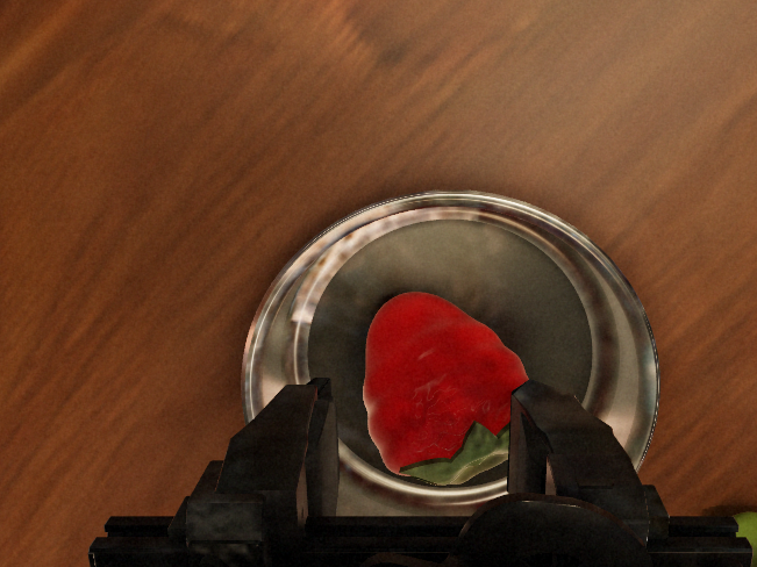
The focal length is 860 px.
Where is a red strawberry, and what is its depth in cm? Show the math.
Pixel: (422, 347)
Opposite edges: (415, 478), (460, 310)
Apparent span = sqrt((460 - 415)^2 + (478 - 310)^2) = 174 px
Real span: about 4.0 cm
Depth = focal length * real span / apparent span = 860 * 4.0 / 174 = 19.8 cm
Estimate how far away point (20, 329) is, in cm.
22.4
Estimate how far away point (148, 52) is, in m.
0.200
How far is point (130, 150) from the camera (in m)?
0.208
